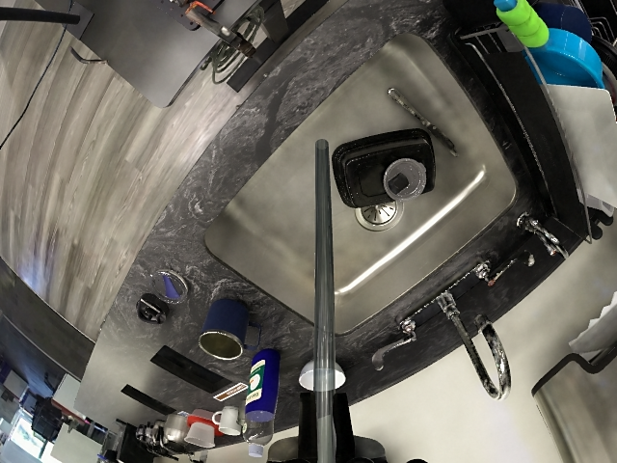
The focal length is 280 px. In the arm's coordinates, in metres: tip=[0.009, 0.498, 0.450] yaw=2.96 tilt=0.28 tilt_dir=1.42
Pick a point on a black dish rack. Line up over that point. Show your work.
Black dish rack: pixel (543, 134)
Going straight down, the gripper lands at: (310, 153)
Gap right in the picture ≈ 0.319 m
Gap up in the picture ≈ 0.117 m
Picture right, in the arm's axes = (cos(yaw), sin(yaw)) = (cos(2.96), sin(2.96)) = (-0.984, 0.181)
Picture up, in the arm's axes = (-sin(yaw), cos(yaw)) = (-0.181, -0.984)
Move = gap right × picture right + gap up × picture up = 0.319 × (-0.984, 0.181) + 0.117 × (-0.181, -0.984) = (-0.335, -0.057) m
Target = tip + move = (0.009, 0.498) + (-0.335, -0.057) = (-0.326, 0.441) m
Distance to move = √((-0.335)² + (-0.057)²) = 0.340 m
Lined up already (within 0.02 m)? 0.340 ≥ 0.02, so no
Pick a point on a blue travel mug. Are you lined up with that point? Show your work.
Blue travel mug: pixel (223, 324)
Going straight down, the gripper lands at: (310, 153)
Gap right in the picture ≈ -0.164 m
Gap up in the picture ≈ -0.256 m
Picture right, in the arm's axes = (cos(yaw), sin(yaw)) = (cos(2.96), sin(2.96)) = (-0.984, 0.181)
Picture up, in the arm's axes = (-sin(yaw), cos(yaw)) = (-0.181, -0.984)
Move = gap right × picture right + gap up × picture up = -0.164 × (-0.984, 0.181) + (-0.256) × (-0.181, -0.984) = (0.208, 0.222) m
Target = tip + move = (0.009, 0.498) + (0.208, 0.222) = (0.217, 0.720) m
Distance to move = √(0.208² + 0.222²) = 0.304 m
Lined up (within 0.02 m)? 0.304 ≥ 0.02, so no
